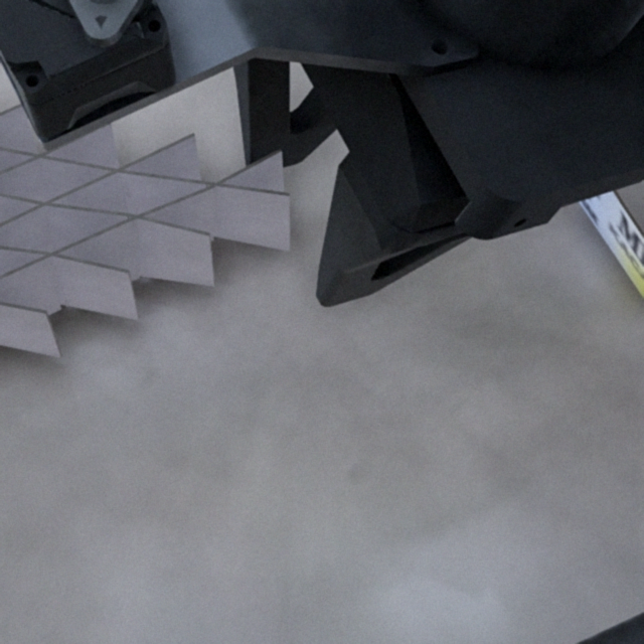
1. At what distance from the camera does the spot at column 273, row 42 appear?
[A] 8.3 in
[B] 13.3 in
B
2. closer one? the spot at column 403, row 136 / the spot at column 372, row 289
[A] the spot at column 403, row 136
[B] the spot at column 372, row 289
A
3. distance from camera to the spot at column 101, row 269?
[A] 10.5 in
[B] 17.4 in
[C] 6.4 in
B
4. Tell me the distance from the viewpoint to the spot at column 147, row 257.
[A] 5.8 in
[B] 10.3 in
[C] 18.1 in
C
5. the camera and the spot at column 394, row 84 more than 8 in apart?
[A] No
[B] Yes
B
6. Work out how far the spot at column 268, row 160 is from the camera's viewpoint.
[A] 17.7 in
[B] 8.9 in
A
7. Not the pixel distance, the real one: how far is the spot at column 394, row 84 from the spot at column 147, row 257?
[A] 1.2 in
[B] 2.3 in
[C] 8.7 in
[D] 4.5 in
D
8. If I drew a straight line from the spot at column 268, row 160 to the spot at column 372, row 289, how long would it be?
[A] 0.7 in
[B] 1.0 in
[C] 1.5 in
C
